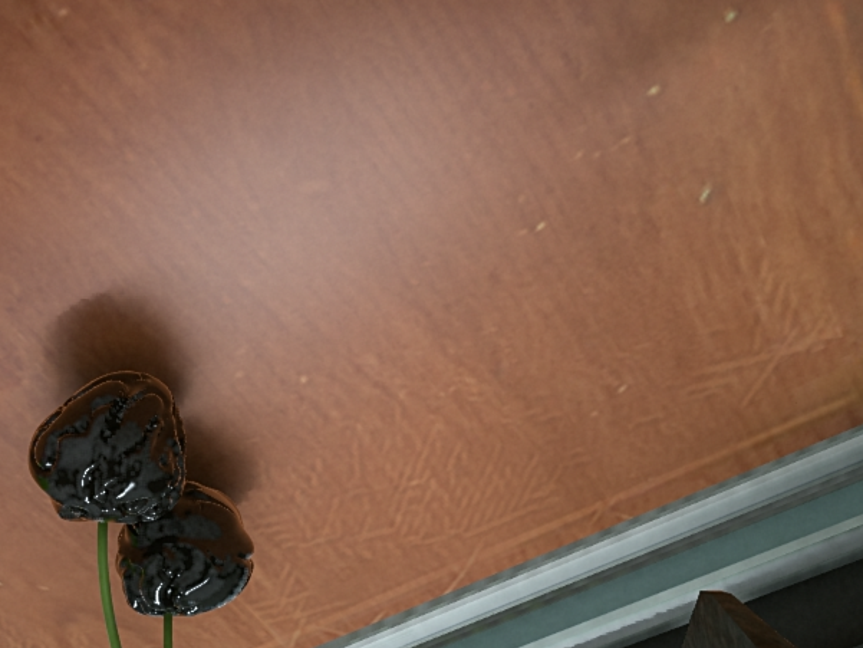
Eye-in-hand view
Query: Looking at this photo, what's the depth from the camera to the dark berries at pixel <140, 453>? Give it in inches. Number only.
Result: 6
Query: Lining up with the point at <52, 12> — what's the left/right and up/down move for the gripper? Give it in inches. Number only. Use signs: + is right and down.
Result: -2, -2
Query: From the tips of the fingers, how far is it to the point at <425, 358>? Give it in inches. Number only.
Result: 3
